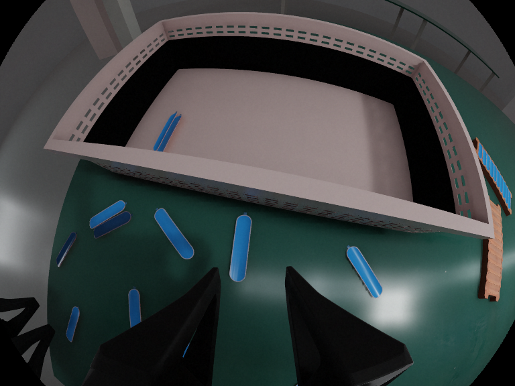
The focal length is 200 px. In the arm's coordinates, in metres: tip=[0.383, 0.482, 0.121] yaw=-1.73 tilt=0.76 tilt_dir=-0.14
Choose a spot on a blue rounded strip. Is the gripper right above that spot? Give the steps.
Blue rounded strip: pixel (237, 270)
Where the gripper would land: (254, 273)
Offset right in the image ≈ -0.015 m
Offset up in the image ≈ 0.003 m
Image right, in the arm's axes = (cos(yaw), sin(yaw)) = (cos(-1.73), sin(-1.73)) = (-0.159, -0.987)
Image up, in the arm's axes = (-sin(yaw), cos(yaw)) = (0.987, -0.159)
Move = offset right · image right + offset up · image up = -0.015 · (-0.159, -0.987) + 0.003 · (0.987, -0.159) = (0.005, 0.014) m
Goal = tip + move = (0.383, 0.482) + (0.005, 0.014) = (0.388, 0.496) m
Distance to move = √(0.005² + 0.014²) = 0.015 m
Lined up (within 0.02 m)? 0.015 < 0.02, so yes
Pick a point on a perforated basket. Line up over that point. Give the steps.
Perforated basket: pixel (295, 135)
Where the gripper would land: (254, 273)
Offset right in the image ≈ 0.049 m
Offset up in the image ≈ 0.145 m
Image right, in the arm's axes = (cos(yaw), sin(yaw)) = (cos(-1.73), sin(-1.73)) = (-0.159, -0.987)
Image up, in the arm's axes = (-sin(yaw), cos(yaw)) = (0.987, -0.159)
Move = offset right · image right + offset up · image up = 0.049 · (-0.159, -0.987) + 0.145 · (0.987, -0.159) = (0.135, -0.071) m
Goal = tip + move = (0.383, 0.482) + (0.135, -0.071) = (0.518, 0.411) m
Distance to move = √(0.135² + (-0.071)²) = 0.153 m
Lined up already (within 0.02 m)? 0.153 ≥ 0.02, so no
